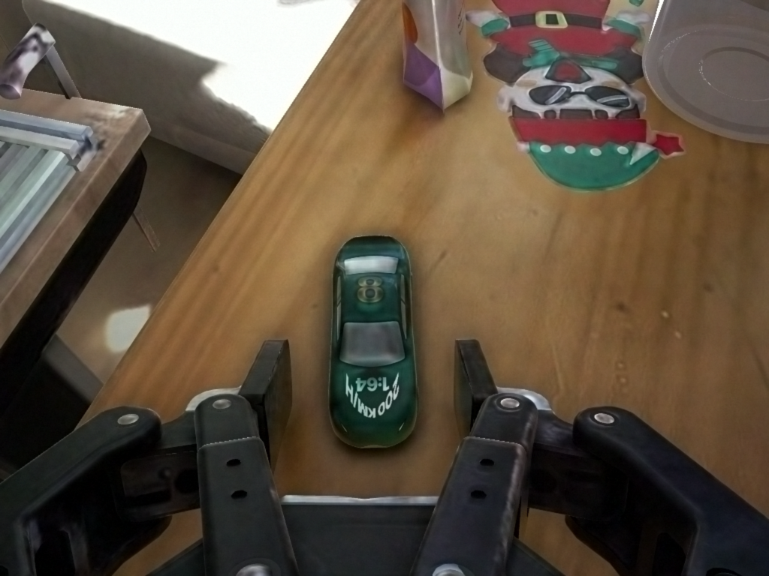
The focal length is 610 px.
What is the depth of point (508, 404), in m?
0.131
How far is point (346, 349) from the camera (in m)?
0.185
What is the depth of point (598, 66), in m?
0.280
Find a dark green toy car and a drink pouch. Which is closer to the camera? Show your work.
Dark green toy car: at (375, 322), depth: about 18.5 cm
Drink pouch: at (446, 57), depth: about 24.4 cm
Comparison: 18.5 < 24.4
Closer to the camera: dark green toy car
